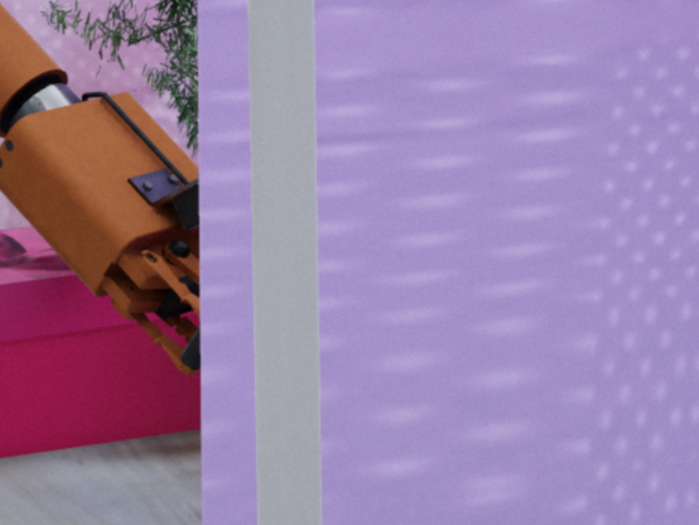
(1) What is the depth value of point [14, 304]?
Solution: About 6.1 ft
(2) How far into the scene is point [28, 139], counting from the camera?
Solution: About 5.3 ft
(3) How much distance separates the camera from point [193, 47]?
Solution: About 5.8 ft
